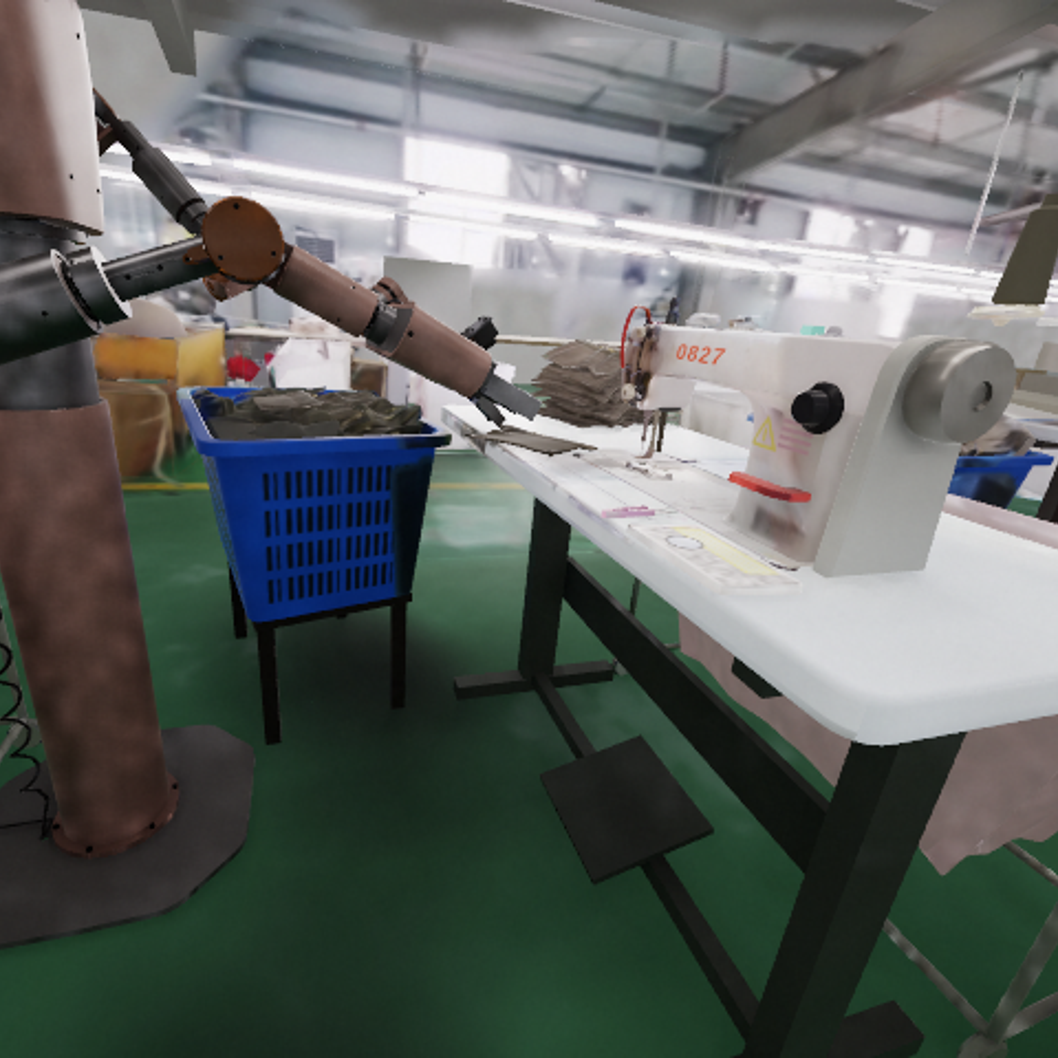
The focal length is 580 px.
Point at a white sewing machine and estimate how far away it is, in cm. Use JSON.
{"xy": [871, 490], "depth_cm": 53.0}
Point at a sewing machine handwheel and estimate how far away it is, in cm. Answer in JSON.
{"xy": [942, 411], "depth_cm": 47.5}
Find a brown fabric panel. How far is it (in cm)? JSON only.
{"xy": [514, 435], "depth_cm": 109.8}
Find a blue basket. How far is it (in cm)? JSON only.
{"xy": [289, 556], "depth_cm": 119.7}
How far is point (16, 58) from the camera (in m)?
0.638
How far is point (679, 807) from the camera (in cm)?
113.0
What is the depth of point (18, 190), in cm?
68.2
